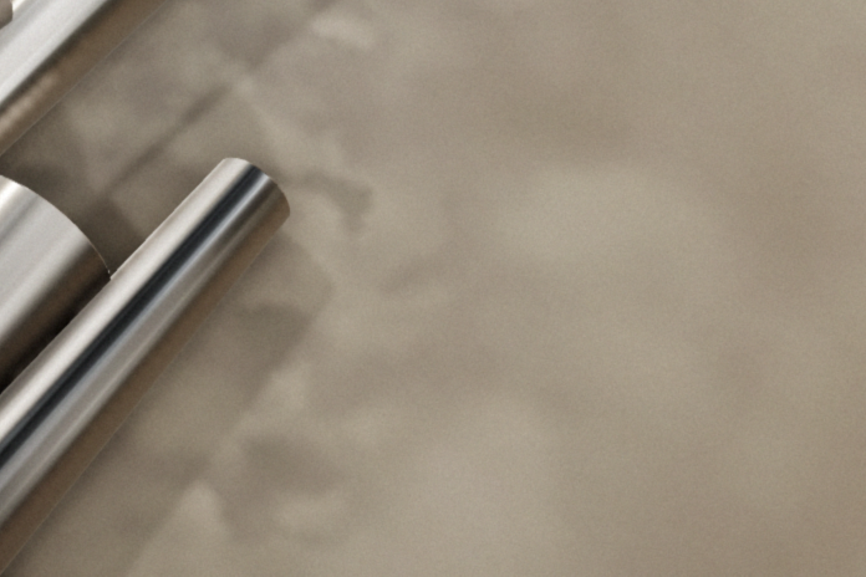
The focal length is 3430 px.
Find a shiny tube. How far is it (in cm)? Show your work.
Position in the image: (112, 346)
Edge pixels: (56, 335), (139, 402)
Apparent size = √((139 - 56)² + (402 - 335)²) = 107 px
True size ≈ 1.2 cm
Distance = focal length × true size / apparent size = 3430 × 1.2 / 107 = 38.5 cm
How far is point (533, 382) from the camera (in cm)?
39.9
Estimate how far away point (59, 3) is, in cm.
41.2
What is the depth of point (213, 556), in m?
0.39
